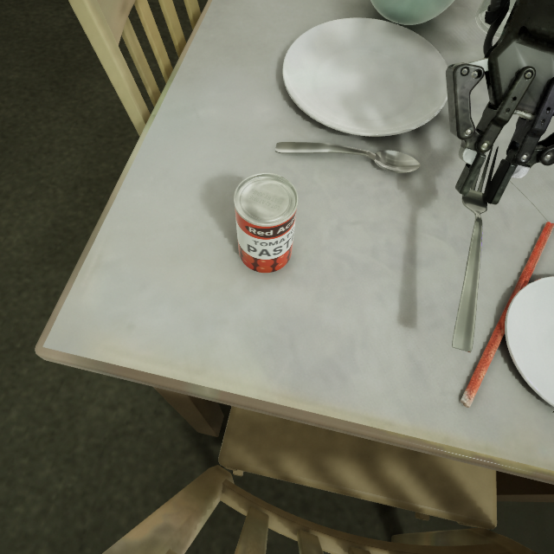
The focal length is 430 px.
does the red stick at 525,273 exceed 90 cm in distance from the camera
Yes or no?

No.

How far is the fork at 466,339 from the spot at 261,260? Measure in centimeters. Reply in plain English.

Looks like 18.6 cm.

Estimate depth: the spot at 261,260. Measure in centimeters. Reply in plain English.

It's about 40.3 cm away.

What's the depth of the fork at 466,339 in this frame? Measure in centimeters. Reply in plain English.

Roughly 33.9 cm.

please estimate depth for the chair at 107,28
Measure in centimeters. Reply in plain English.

Roughly 50.5 cm.

